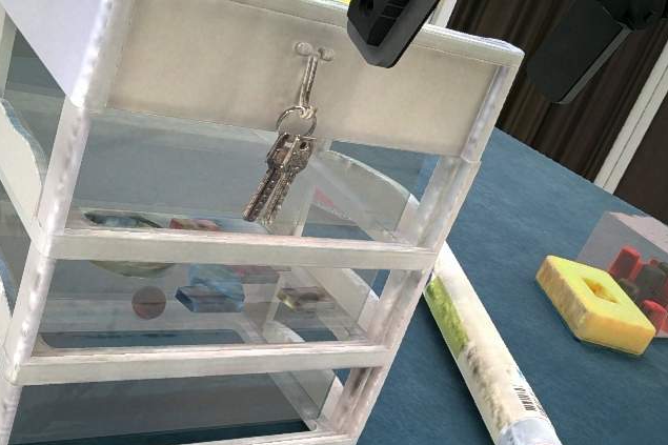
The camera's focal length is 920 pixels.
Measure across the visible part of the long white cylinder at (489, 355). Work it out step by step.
Actual size: about 3.6 cm
Endpoints: (460, 370), (506, 347)
Size in pixels = sqrt((506 - 460)^2 + (370 - 347)^2) = 51 px
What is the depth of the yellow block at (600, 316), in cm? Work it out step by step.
Actual size: about 12.5 cm
Endpoints: (547, 255), (636, 358)
Size in pixels = sqrt((636 - 547)^2 + (358 - 255)^2) = 136 px
Distance = focal length * actual size / size in pixels = 920 * 12.5 / 136 = 84.6 cm
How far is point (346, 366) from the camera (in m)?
0.489
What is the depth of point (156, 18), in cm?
33.9
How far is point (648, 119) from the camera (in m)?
1.695
